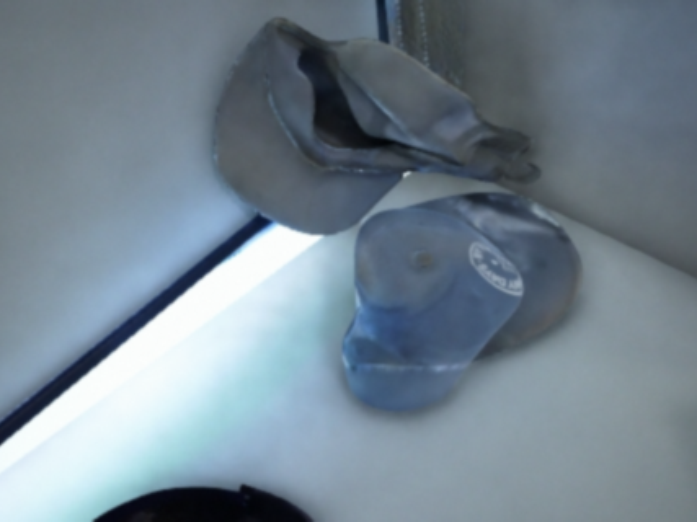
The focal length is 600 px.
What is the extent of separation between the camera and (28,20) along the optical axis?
33.7 cm

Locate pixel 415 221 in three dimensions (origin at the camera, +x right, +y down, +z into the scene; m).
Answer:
(0.053, -0.032, 0.482)

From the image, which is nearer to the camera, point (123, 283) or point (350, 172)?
point (123, 283)

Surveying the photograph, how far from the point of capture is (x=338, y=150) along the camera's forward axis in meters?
0.509

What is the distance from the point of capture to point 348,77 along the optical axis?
0.477m

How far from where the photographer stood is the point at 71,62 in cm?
36.6

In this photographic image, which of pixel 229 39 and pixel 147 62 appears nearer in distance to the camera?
pixel 147 62

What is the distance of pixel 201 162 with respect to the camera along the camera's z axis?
483 mm

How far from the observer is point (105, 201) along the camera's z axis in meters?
0.425

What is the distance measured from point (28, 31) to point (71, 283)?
6.86 inches

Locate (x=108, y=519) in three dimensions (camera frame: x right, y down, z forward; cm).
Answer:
(-15.5, 16.7, 38.5)

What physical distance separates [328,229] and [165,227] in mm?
142

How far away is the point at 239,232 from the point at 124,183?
13.2cm

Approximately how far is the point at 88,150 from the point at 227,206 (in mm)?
148

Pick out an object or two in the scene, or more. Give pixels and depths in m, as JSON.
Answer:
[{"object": "grey hat", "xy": [350, 123], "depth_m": 0.535}, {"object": "light blue cap", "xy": [431, 322], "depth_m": 0.425}]

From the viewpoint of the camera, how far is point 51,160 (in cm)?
38.0

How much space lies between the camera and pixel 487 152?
546 mm

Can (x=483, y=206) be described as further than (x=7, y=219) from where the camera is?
Yes
